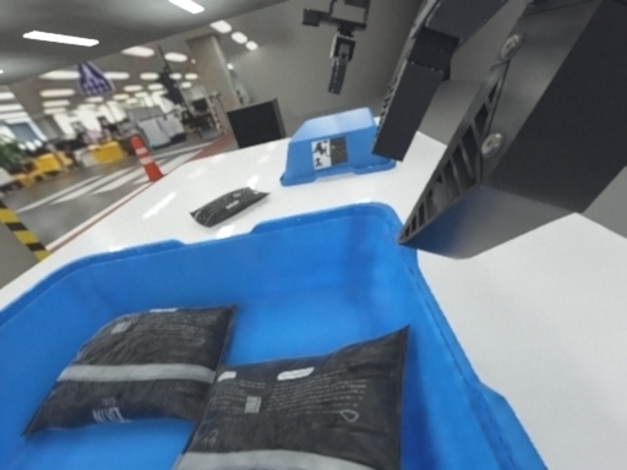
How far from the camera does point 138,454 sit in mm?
161

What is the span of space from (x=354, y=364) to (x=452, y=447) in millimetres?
47

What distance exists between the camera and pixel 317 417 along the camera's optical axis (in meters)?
0.112

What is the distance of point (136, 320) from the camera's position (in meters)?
0.208

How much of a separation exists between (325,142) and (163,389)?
443 mm

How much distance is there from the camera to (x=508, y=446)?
0.242 feet

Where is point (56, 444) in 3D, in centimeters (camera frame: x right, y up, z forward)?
(-17.9, -14.7, 17.8)

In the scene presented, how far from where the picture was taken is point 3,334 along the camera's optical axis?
0.634ft

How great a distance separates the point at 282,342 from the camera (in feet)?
0.684

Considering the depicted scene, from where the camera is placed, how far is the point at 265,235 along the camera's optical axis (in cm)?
23.0

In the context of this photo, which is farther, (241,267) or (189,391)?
(241,267)

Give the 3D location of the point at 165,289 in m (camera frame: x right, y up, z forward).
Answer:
(-0.145, -0.054, 0.250)

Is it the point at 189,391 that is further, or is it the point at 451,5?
the point at 189,391

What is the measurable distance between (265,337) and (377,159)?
1.261 feet

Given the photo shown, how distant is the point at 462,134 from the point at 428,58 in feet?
0.351

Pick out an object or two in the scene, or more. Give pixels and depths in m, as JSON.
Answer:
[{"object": "black packet", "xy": [208, 216], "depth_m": 0.435}]

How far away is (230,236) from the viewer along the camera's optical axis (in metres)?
0.237

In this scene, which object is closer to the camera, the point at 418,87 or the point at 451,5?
the point at 451,5
